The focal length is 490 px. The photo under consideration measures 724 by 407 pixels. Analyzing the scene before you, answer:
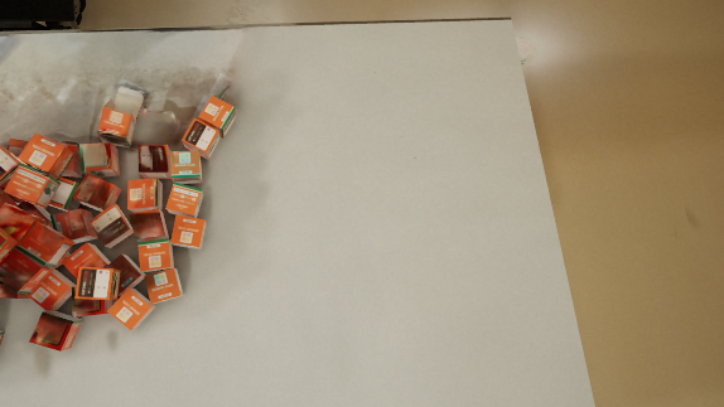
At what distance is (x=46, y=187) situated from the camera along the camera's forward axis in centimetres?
74.0

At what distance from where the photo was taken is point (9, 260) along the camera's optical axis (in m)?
0.705

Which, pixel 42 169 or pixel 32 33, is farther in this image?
pixel 32 33

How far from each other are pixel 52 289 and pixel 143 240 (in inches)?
6.01

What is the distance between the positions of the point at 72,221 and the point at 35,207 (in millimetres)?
59

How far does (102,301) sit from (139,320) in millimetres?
65

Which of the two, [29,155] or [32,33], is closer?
[29,155]

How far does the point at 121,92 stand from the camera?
34.69 inches

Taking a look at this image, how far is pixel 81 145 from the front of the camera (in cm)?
80.4

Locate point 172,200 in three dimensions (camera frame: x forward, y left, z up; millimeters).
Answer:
(827, 339, 4)

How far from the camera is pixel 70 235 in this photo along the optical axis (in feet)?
2.546

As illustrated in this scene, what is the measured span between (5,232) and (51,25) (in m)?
1.186

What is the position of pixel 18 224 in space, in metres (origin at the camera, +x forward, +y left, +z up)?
(0.716, 0.530, -0.032)

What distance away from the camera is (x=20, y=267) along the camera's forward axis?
0.707 meters

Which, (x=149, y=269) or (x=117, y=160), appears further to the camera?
(x=117, y=160)

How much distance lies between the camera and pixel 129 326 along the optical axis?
774mm

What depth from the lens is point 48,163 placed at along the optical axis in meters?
0.742
